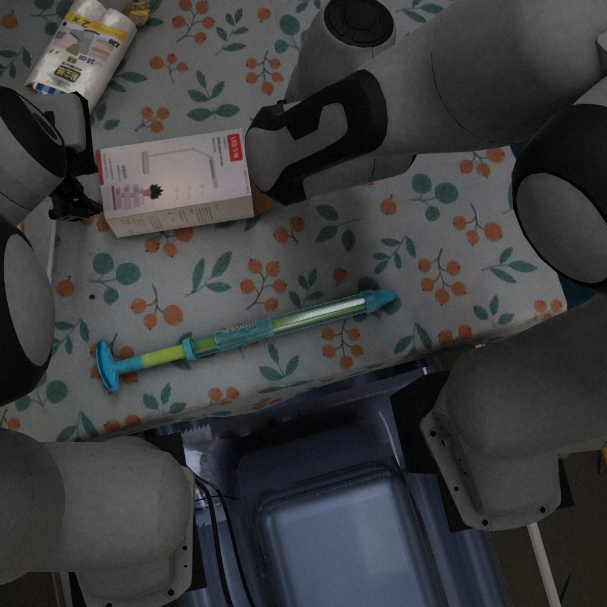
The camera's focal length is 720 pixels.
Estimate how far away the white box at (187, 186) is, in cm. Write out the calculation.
Actual size ≈ 12.6 cm
Opposite edges: (180, 137), (194, 226)
Size in the image = √((194 − 180)² + (226 − 137)²) = 90 px
Distance = focal length × actual size ÷ size in the image = 720 × 12.6 ÷ 90 = 100.8 cm
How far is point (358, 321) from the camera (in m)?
1.026
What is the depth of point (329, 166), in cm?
62.3
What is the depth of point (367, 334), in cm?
102.2
